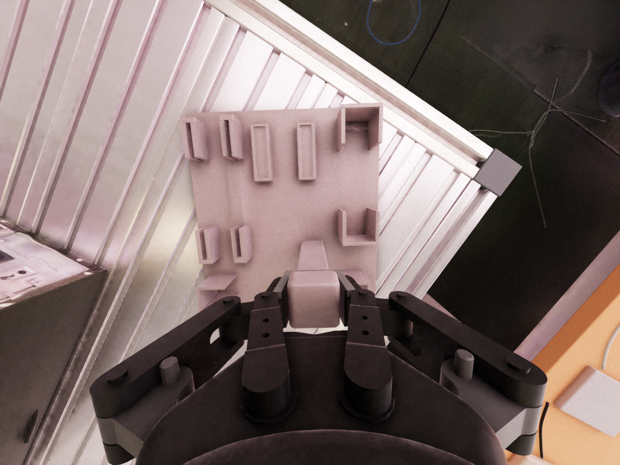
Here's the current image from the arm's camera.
- Depth of the flat light grey block @ (595, 393) from the viewer?
- About 343 mm.
- Would you say point (369, 115) or the parts holder @ (317, 211) is farther from the camera?
- The parts holder @ (317, 211).
- Point (300, 30) is how far from the camera?
- About 222 mm.
- Point (23, 31) or point (563, 422): which one is nearer the camera?
- Point (23, 31).
- Is the gap between the camera and point (233, 170) smaller than 600 mm? Answer yes or no.
- Yes.
